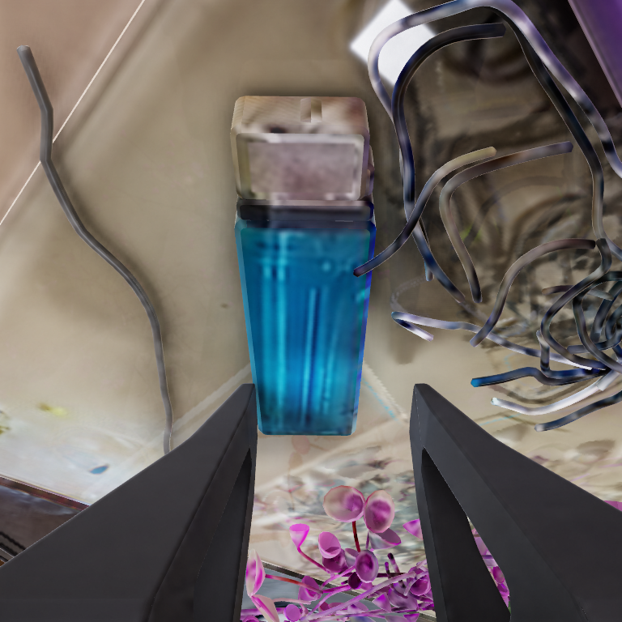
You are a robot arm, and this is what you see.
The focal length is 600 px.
I need to know: is the flower sprig at pixel (382,513) over 30 centimetres from the camera? No
Say the depth of the blue lighter at pixel (312,369). 12.8 centimetres
Camera distance of the metal wire at pixel (398,318)? 12.7 centimetres
Can you tell how far the spot at (416,585) is from the camera? 19.3 centimetres
I'd like the distance from the camera to the spot at (172,74). 9.3 centimetres
Is the spot at (212,381) nearer the camera than the spot at (359,66) is? No
